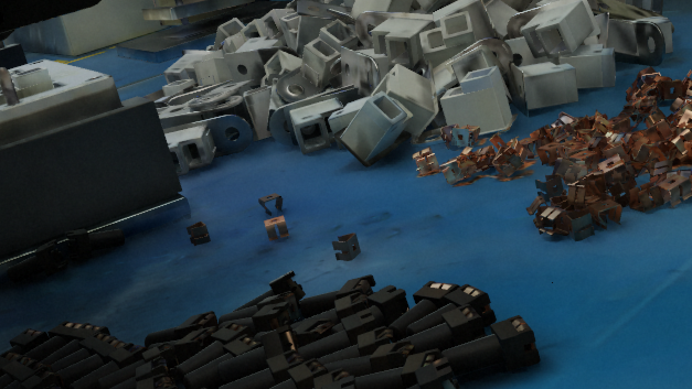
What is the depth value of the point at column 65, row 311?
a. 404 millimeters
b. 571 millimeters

a

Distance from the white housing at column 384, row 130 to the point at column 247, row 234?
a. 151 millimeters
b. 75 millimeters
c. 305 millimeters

b

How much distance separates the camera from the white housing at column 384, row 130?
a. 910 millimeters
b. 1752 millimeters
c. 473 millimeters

c

